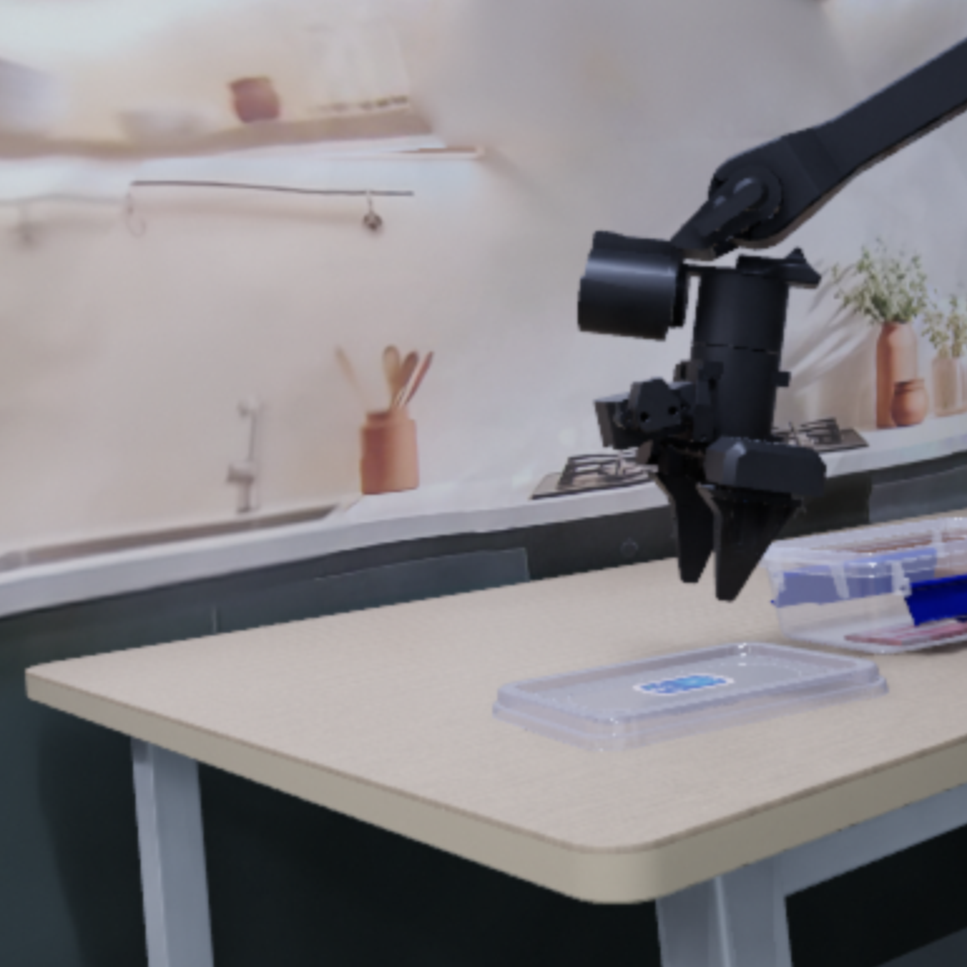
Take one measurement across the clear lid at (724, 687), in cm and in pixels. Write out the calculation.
True size ≈ 22.0 cm
Edges: (513, 725), (873, 661)
Apparent size = sqrt((873 - 513)^2 + (725 - 661)^2) = 366 px
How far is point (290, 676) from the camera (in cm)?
104.4
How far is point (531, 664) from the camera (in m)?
1.003
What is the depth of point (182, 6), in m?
1.422
